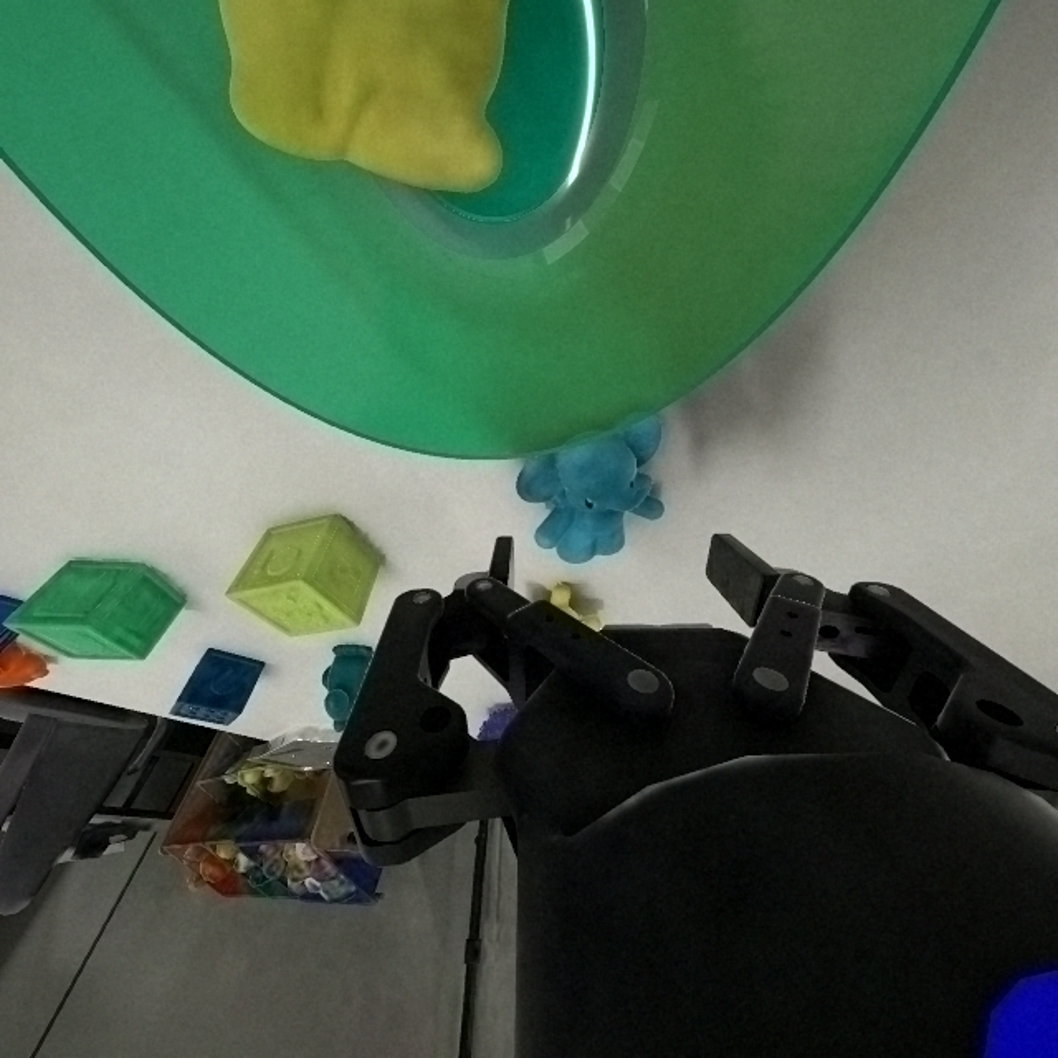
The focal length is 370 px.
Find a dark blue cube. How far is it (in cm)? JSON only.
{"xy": [222, 693], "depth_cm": 37.1}
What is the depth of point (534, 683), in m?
0.102
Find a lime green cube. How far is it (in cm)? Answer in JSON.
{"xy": [306, 564], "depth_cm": 21.1}
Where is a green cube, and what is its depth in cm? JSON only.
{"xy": [121, 625], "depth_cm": 26.4}
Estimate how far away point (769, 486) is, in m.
0.223
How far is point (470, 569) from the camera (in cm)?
28.4
